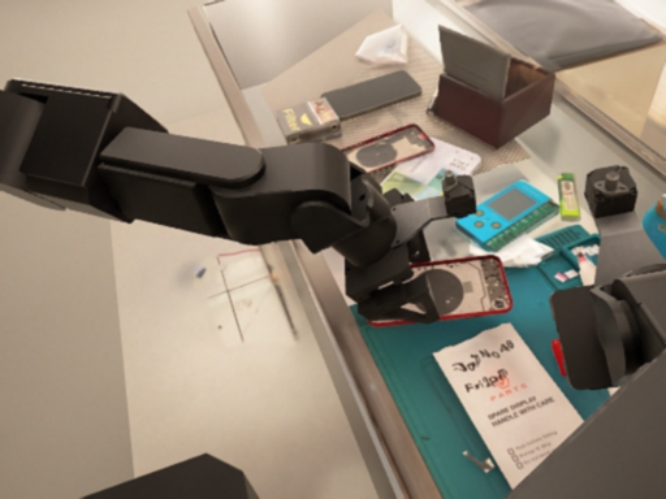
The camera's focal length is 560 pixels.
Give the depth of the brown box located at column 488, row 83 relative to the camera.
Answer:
73.9 centimeters.
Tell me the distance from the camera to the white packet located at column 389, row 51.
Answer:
99.1 centimeters.
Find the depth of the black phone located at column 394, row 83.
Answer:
91.5 centimeters.
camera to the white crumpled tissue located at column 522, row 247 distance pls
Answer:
64.9 centimeters.
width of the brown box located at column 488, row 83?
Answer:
16.4 centimeters.
